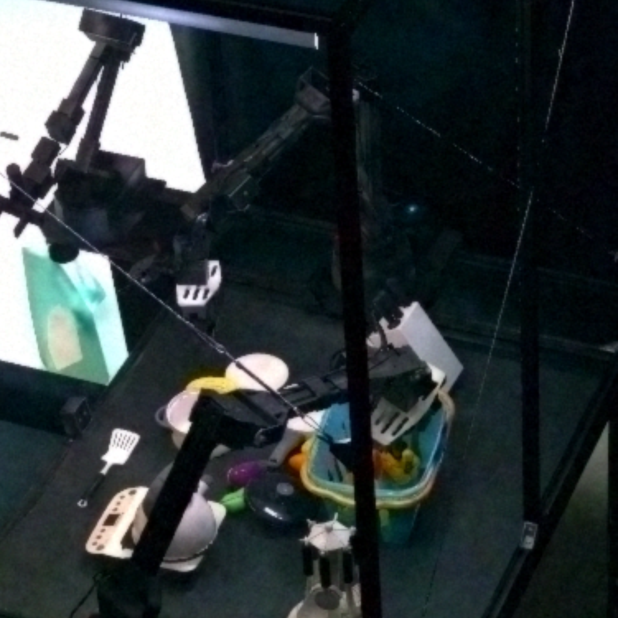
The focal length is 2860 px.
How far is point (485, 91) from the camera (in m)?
4.60
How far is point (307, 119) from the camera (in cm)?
439.4
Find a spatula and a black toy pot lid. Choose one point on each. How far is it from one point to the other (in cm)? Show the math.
Spatula: at (116, 452), depth ≈ 443.8 cm
Black toy pot lid: at (269, 505), depth ≈ 426.9 cm
Offset across the image ≈ 23.6 cm
Depth offset = 443.8 - 426.9 = 16.9 cm
Distance = √(offset across the image² + depth offset²) = √(23.6² + 16.9²) = 29.0 cm
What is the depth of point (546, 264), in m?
4.70
